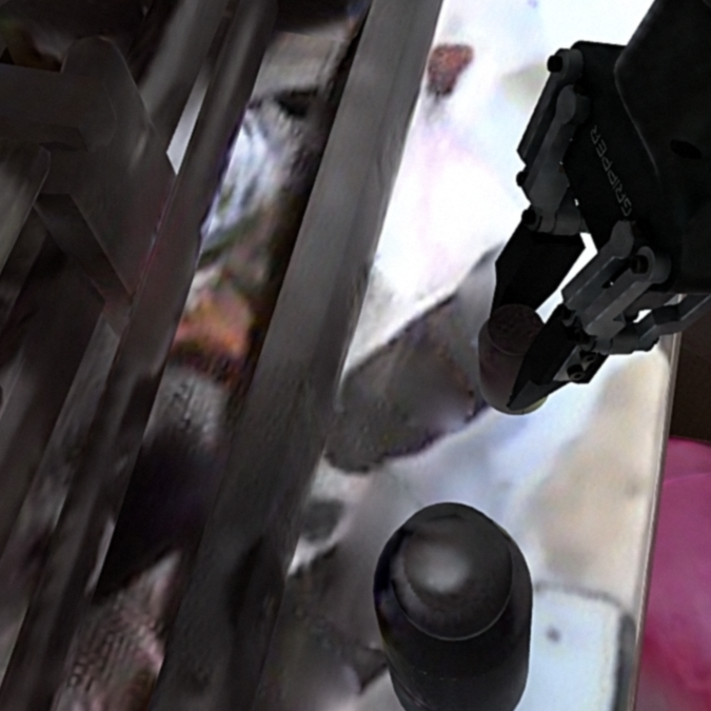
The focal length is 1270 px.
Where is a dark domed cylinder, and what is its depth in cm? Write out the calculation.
Location: (454, 684)
Opposite edges: (378, 621), (531, 621)
Apparent size = 531 - 378 = 153 px
True size ≈ 4.4 cm
Depth = focal length * true size / apparent size = 1270 * 4.4 / 153 = 36.5 cm
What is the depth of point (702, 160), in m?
0.34
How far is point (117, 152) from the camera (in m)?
0.40
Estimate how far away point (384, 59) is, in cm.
50.8
